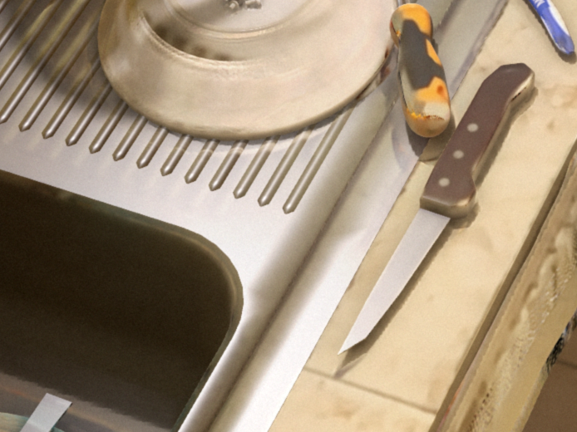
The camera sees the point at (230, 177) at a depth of 1.73 meters.
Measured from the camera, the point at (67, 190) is 1.73 meters away.
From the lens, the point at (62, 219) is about 1.75 meters away.
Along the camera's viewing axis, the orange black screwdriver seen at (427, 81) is 1.72 meters out.
